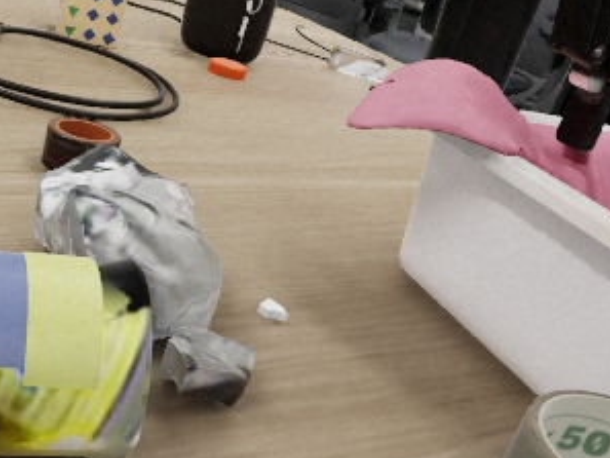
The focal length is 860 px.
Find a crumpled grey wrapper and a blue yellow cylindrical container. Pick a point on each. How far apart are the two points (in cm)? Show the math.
Crumpled grey wrapper: at (183, 292), depth ≈ 35.4 cm
Blue yellow cylindrical container: at (50, 344), depth ≈ 24.6 cm
Offset across the image ≈ 3.9 cm
Depth offset = 35.4 − 24.6 = 10.8 cm
Distance = √(offset across the image² + depth offset²) = √(3.9² + 10.8²) = 11.5 cm
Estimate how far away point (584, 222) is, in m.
0.352
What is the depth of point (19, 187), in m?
0.475
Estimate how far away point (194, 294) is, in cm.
35.7
